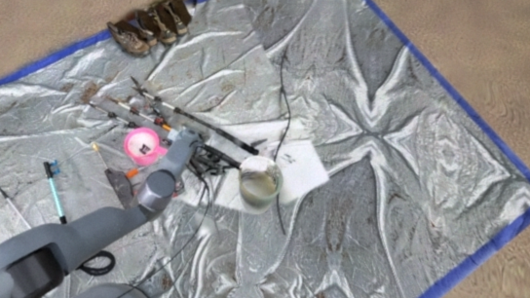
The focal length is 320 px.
depth to the plastic container ... 1.43 m
depth to the black spray gun near (115, 179) ... 1.40 m
depth to the brown laced boot near (131, 38) ... 1.69 m
depth to the black hiking pole near (248, 148) ... 1.49 m
depth to the pink water dipper near (132, 139) ... 1.43 m
the plastic container span across ... 0.17 m
distance from the plastic container near (256, 193) to the black spray gun near (115, 179) ... 0.63 m
